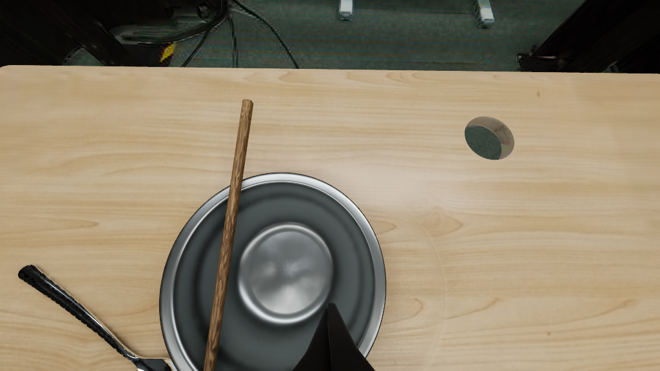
Question: Need the farther of the metal spoon @ (142, 364) and the brown wooden chopstick @ (216, 309) from the camera.
Answer: I think the metal spoon.

Question: Need the farther of the spot at (304, 253) and the spot at (521, 60) from the camera.
Answer: I think the spot at (521, 60).

Question: Need the farther of the spot at (45, 326) and the spot at (197, 322) from the camera.
Answer: I think the spot at (45, 326).

Question: How far from the camera would you say the spot at (401, 308) is? (Unit: millimetres)
Answer: Estimated at 175 mm.

Question: Estimate the camera's range to the spot at (627, 278). (Unit: millimetres)
Answer: About 183 mm from the camera.

Question: Tell me the distance from the camera to the spot at (606, 316). (Unit: millimetres)
Answer: The depth is 174 mm.

